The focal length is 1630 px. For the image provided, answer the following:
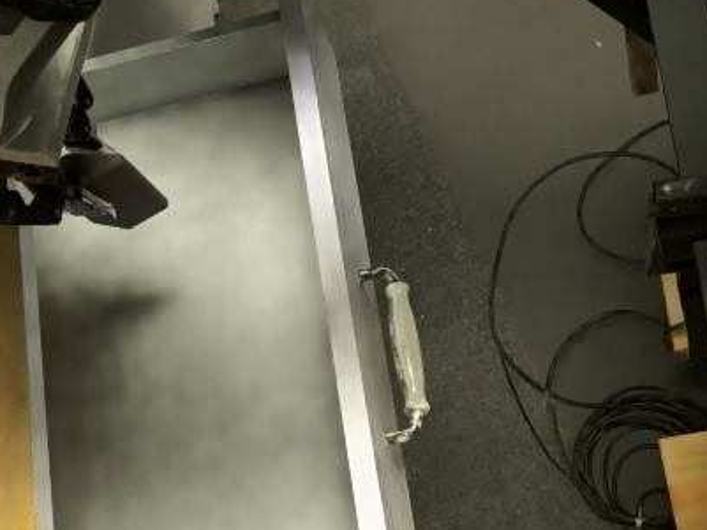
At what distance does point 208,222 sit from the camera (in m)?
1.30

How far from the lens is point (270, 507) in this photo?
3.933ft

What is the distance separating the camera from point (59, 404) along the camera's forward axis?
1.27 m

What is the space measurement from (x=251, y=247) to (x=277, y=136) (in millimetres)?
99

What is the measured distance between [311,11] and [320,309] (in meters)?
0.24

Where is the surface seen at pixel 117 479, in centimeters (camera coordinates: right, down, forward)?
(-18.0, 16.4, 123.6)

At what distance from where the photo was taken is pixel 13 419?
1124mm

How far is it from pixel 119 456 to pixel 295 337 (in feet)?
0.54

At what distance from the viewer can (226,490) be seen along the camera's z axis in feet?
3.98

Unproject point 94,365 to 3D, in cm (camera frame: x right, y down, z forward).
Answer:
(-20.4, 7.9, 127.8)

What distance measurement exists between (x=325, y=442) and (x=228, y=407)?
83 millimetres

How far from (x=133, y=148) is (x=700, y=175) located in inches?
18.25

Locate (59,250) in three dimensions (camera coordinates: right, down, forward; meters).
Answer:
(-0.241, -0.012, 1.327)

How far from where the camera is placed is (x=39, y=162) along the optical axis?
37.59 inches

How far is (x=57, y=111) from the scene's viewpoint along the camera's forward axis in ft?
3.11

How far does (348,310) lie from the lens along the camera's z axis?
1.13m

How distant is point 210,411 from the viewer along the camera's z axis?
1240mm

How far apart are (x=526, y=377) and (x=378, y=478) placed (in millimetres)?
945
